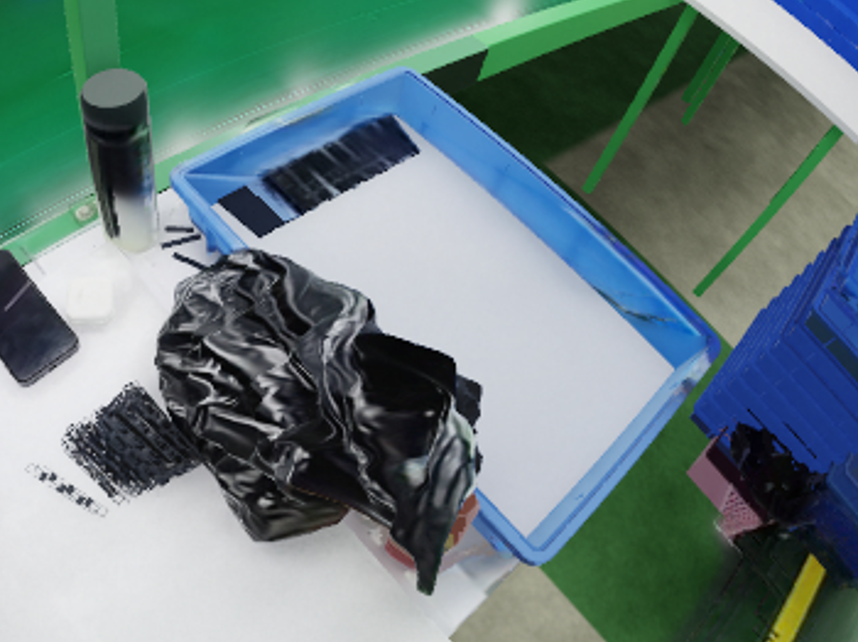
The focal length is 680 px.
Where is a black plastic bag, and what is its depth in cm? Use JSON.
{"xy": [359, 415], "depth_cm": 49.4}
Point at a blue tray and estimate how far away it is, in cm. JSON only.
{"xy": [484, 241], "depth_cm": 83.4}
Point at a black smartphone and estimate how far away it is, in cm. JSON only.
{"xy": [23, 351], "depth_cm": 63.4}
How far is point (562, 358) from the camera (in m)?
0.764
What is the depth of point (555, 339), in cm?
77.6
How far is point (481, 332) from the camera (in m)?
0.763
